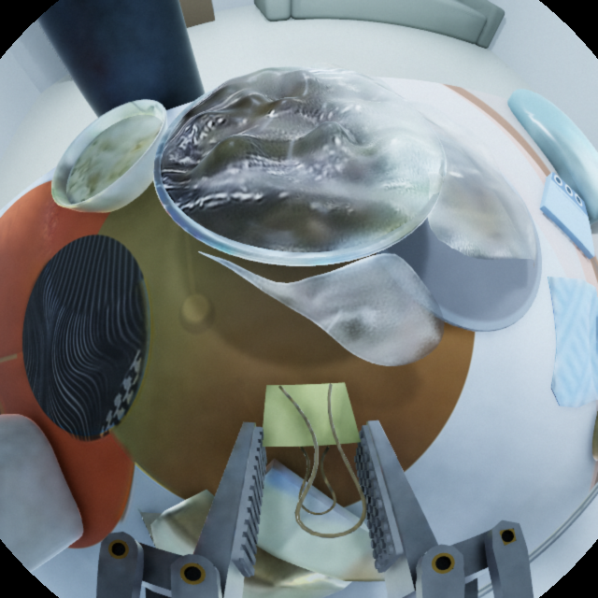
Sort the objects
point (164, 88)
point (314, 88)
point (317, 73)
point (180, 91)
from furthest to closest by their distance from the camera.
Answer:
point (180, 91) → point (164, 88) → point (317, 73) → point (314, 88)

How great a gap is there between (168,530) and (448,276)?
253 mm

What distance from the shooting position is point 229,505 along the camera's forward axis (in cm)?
5.6

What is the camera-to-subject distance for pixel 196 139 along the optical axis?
0.408 ft

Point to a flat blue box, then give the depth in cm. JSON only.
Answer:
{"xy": [561, 202], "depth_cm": 18.3}

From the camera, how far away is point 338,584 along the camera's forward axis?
0.321 ft

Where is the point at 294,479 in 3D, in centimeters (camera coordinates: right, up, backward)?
(-0.2, -10.6, -13.0)

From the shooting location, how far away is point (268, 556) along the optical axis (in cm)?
11.3

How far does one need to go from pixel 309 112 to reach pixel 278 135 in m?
0.029

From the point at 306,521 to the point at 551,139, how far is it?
501 millimetres

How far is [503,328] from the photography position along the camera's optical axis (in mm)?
158

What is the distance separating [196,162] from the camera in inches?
5.14

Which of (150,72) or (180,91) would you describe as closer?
(150,72)

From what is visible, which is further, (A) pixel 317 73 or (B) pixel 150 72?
(B) pixel 150 72

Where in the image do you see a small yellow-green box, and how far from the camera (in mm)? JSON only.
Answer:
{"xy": [325, 408], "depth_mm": 104}

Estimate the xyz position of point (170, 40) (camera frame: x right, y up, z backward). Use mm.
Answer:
(-138, 278, -161)

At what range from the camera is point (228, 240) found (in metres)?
0.130

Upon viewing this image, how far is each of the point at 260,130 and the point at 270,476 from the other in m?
0.186

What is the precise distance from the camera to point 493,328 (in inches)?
6.20
